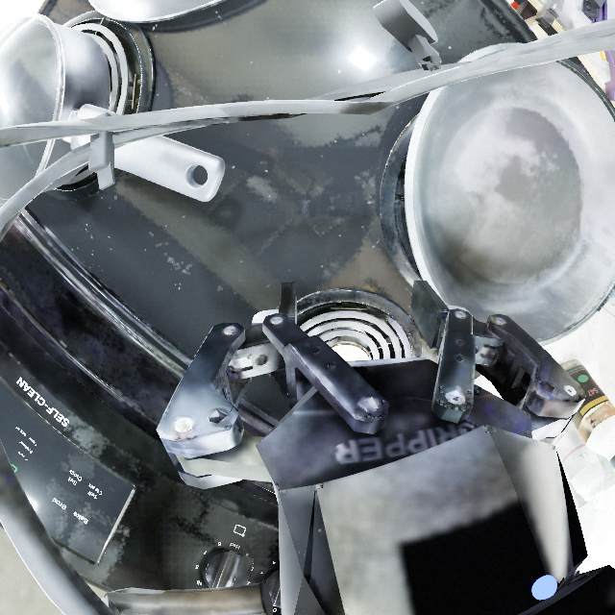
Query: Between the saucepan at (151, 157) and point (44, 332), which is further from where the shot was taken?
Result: Point (44, 332)
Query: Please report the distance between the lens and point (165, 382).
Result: About 0.344 m
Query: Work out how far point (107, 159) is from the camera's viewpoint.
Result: About 0.065 m
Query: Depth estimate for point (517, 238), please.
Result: About 0.254 m
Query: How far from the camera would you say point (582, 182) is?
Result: About 0.215 m
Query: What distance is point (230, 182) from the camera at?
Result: About 0.267 m
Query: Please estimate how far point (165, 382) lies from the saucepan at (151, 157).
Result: About 0.272 m
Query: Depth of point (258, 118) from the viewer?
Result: About 0.082 m
